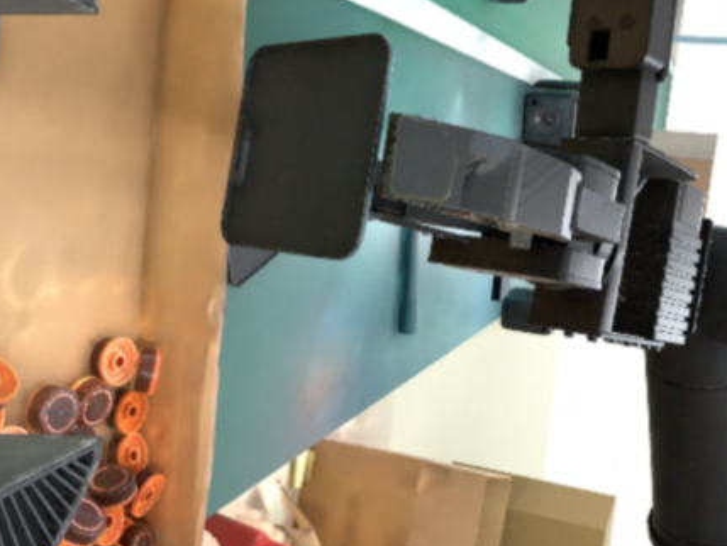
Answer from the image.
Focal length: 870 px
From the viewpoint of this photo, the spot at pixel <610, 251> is 39.6 cm away.
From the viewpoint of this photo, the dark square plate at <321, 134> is 29.7 cm away.
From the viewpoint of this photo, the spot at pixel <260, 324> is 66.9 cm away.
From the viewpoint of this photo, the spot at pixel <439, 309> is 112.0 cm away.
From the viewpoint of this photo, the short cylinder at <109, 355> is 48.4 cm away.
